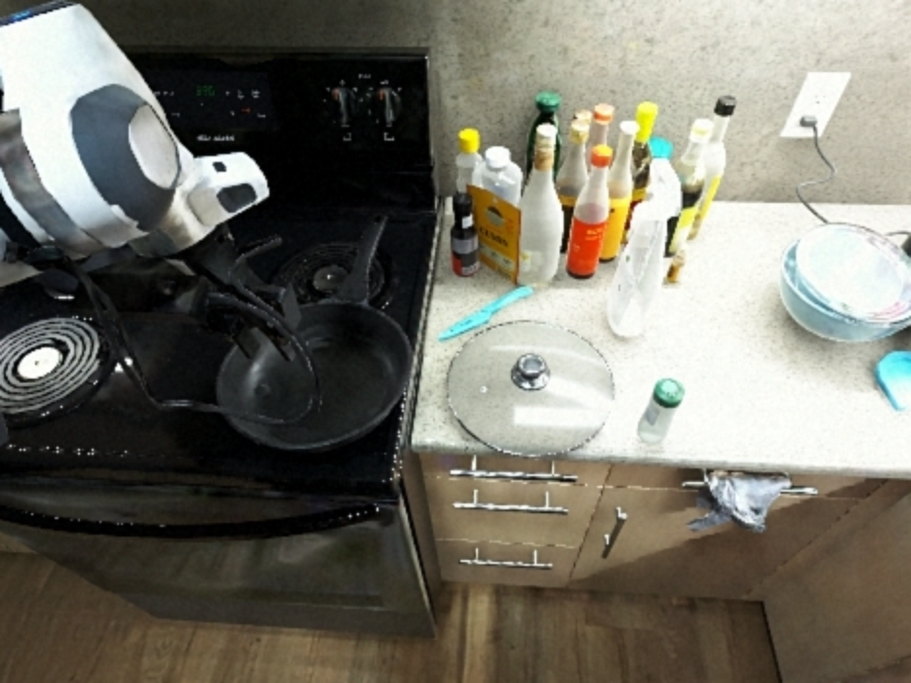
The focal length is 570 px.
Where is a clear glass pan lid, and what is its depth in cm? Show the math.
Position in the image: (564, 387)
Edges: (446, 389), (613, 389)
Size in the image = 613 - 446 = 167 px
True size: about 26.2 cm
Depth = focal length * true size / size in the image = 570 * 26.2 / 167 = 89.4 cm
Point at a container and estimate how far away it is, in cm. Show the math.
Position in the image: (486, 176)
Edges: (478, 165), (520, 187)
Size in the image = sqrt((520 - 478)^2 + (187 - 165)^2) = 47 px
True size: about 8.2 cm
Depth = focal length * true size / size in the image = 570 * 8.2 / 47 = 99.4 cm
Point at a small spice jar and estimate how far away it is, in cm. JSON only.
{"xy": [654, 418], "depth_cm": 79.0}
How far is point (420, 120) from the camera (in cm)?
94.3
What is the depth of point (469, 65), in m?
1.002
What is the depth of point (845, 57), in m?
0.948
